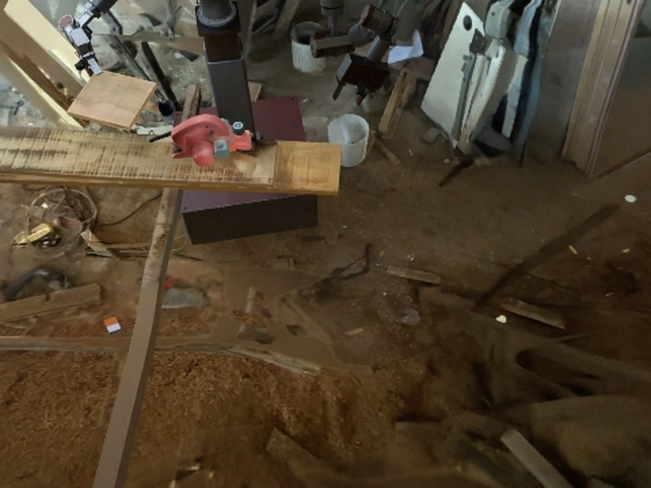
the white bucket @ (350, 141) further from lens than the small light-brown board @ (99, 94)
Return a boolean. Answer: true
Which is farther from the spot the photo was taken from, the long wooden beam @ (122, 424) or the long yellow stained plank @ (25, 155)? Answer: Between the long yellow stained plank @ (25, 155) and the long wooden beam @ (122, 424), the one that lies farther from the camera is the long yellow stained plank.
So how far away from us is the spot at (198, 110) in this picture? Answer: From where the picture was taken, the spot at (198, 110) is about 2.49 m away.
Looking at this photo, would you say the spot at (58, 278) is nearer to the camera than the spot at (324, 8)? Return a boolean. Answer: false
